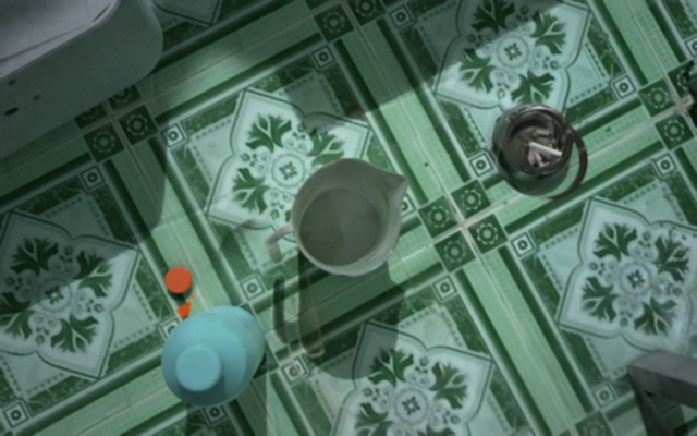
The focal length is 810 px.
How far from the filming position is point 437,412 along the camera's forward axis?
0.935 m

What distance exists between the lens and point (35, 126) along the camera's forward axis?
0.839 m

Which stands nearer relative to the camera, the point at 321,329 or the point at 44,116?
the point at 44,116

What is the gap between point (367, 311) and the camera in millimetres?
939

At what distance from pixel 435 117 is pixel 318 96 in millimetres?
140

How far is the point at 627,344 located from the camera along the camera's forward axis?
951mm

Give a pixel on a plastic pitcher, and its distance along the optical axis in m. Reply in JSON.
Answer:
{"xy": [345, 233], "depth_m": 0.939}

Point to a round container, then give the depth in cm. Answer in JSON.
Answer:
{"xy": [508, 149], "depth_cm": 93.5}

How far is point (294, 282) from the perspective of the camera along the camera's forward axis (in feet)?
3.076

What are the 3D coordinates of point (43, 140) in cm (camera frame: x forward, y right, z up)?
(93.5, -35.3, 9.0)

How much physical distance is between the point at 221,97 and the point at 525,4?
14.97 inches

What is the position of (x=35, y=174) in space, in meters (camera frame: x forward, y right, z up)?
(0.932, -0.361, 0.050)

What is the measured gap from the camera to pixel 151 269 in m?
0.931

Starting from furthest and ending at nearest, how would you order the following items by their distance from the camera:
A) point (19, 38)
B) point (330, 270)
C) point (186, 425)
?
point (186, 425), point (330, 270), point (19, 38)

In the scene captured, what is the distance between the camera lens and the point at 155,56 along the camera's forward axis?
0.869 metres

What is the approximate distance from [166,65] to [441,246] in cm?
38.6

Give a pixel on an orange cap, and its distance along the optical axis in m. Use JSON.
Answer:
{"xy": [181, 282], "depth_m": 0.919}

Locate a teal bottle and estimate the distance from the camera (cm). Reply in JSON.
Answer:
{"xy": [209, 368], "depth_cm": 68.6}

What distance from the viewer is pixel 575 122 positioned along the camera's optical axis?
0.966 metres

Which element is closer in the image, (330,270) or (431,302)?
(330,270)

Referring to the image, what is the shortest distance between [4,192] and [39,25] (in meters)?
0.299
